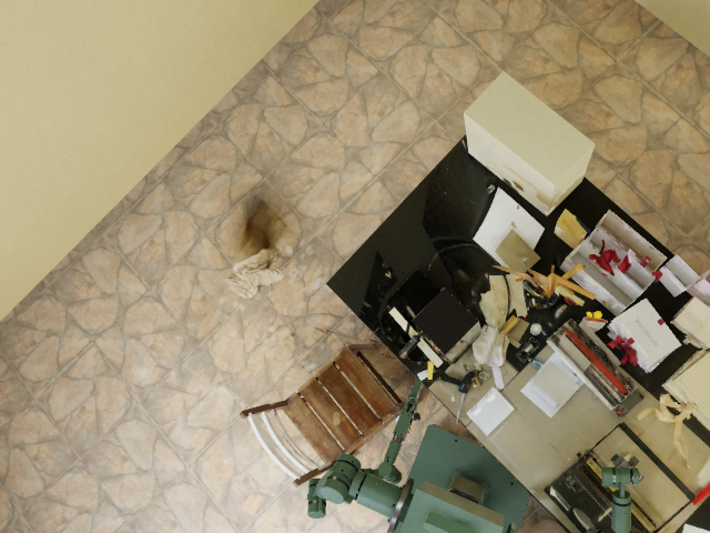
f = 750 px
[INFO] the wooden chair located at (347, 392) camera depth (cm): 349
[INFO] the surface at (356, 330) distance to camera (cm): 398
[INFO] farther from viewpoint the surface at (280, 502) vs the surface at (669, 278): surface at (280, 502)
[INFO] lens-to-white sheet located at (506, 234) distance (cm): 310
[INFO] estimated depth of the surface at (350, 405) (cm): 348
